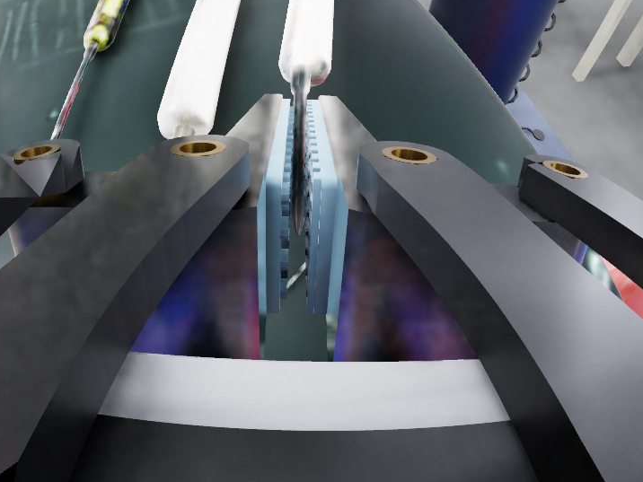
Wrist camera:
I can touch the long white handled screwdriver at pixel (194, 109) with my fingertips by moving 0.034 m left, 0.003 m up and 0.032 m forward.
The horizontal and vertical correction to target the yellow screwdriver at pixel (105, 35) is 0.086 m left and 0.031 m up.
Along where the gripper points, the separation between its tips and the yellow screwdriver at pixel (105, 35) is 0.083 m.
